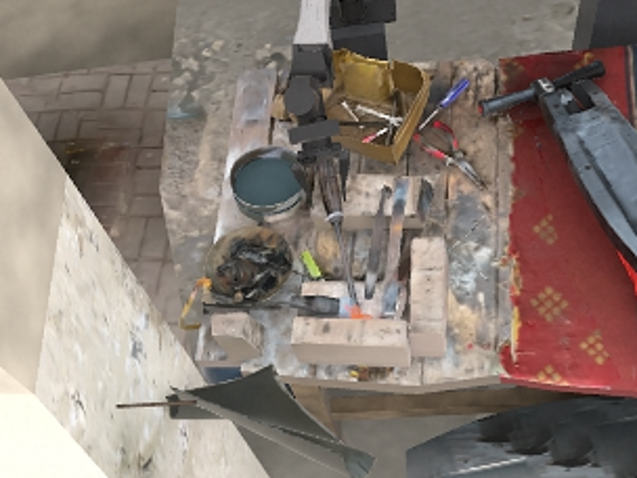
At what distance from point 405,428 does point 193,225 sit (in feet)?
3.231

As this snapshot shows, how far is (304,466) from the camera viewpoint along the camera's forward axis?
2181mm

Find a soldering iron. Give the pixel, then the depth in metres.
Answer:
[323,170], 1.609 metres

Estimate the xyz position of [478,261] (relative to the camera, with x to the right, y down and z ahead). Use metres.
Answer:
(0.302, 0.044, 1.578)

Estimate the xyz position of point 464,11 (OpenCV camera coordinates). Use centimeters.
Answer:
(50.5, -79.5, 300.0)

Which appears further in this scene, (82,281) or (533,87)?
(533,87)

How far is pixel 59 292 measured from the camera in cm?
98.2

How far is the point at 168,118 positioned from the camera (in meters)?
2.956

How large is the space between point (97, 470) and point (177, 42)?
2.351 metres

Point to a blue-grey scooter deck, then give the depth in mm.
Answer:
(627, 172), 1537 mm

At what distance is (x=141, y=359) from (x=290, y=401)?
0.888 feet

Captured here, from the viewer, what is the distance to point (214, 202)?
2718 mm

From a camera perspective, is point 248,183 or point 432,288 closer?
point 432,288

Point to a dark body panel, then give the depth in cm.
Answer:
(250,409), 134.8 cm

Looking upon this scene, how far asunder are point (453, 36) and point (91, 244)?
212.0 cm

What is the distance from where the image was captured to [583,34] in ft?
6.722

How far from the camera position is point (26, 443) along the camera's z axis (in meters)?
1.031

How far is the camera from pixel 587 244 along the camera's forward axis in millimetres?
1568

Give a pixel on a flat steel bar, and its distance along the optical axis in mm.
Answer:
(390, 271), 1521 mm

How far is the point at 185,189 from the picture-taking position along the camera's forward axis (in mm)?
2766

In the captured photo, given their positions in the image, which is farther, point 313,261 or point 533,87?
point 533,87
